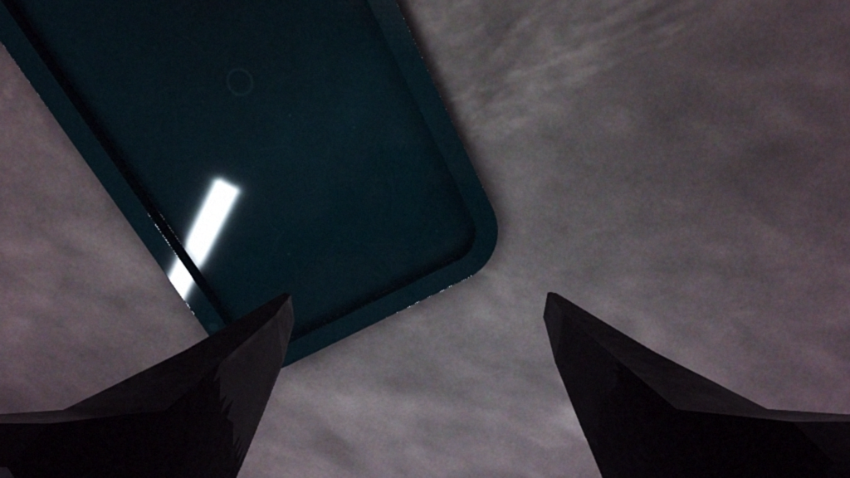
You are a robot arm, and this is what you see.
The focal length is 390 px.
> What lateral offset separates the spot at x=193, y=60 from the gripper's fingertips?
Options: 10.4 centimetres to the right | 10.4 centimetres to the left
10.4 centimetres to the left
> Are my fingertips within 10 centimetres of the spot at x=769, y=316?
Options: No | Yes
No
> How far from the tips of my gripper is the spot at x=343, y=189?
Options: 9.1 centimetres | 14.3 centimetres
9.1 centimetres
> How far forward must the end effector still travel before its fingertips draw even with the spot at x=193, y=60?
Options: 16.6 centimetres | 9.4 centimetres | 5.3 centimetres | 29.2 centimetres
9.4 centimetres
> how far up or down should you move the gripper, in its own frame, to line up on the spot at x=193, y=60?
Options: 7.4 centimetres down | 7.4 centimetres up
7.4 centimetres up
